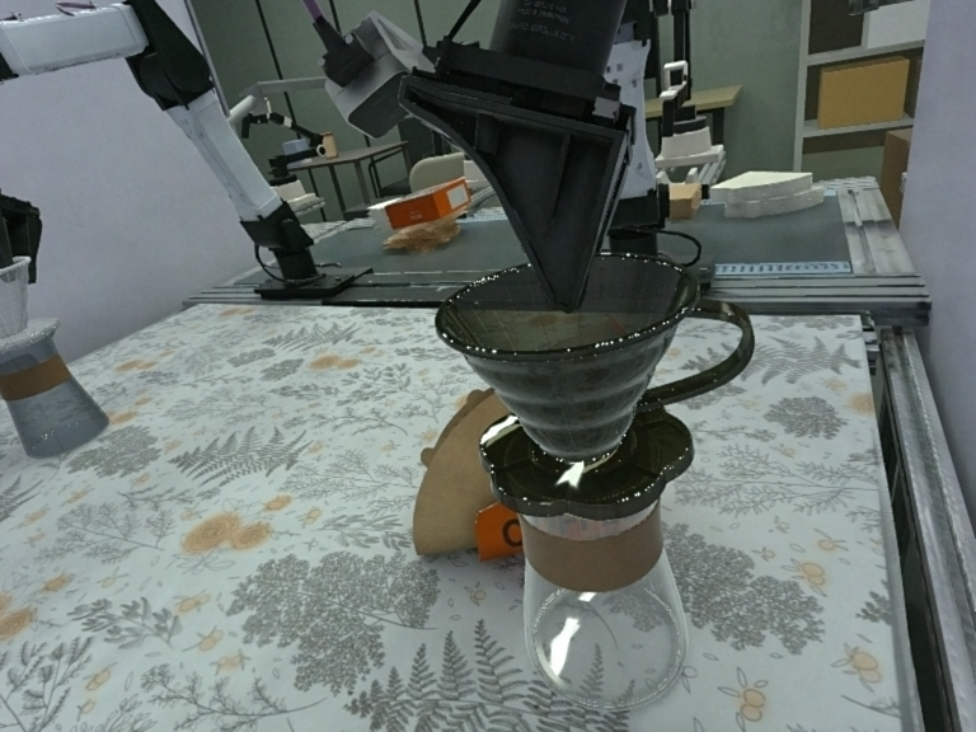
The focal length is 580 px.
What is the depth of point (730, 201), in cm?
98.7
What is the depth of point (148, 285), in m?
1.123
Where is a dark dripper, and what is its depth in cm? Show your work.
Pixel: (600, 411)
Edge pixels: (511, 411), (753, 329)
Apparent size = √((753 − 511)² + (411 − 329)²) = 256 px
Actual size ≈ 9.6 cm
Distance = focal length × actual size ÷ apparent size = 580 × 9.6 ÷ 256 = 21.8 cm
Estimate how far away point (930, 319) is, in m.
0.617
